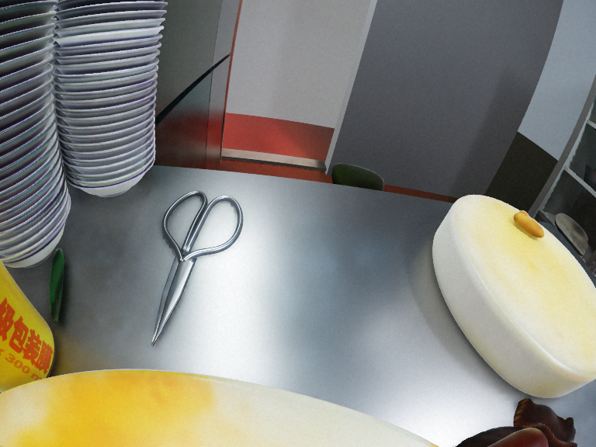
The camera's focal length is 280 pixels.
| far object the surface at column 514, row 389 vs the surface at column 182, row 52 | surface at column 182, row 52 |
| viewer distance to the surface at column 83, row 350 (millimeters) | 169 |
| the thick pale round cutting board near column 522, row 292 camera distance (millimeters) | 244 |
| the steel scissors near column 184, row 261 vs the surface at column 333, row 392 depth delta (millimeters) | 66 |
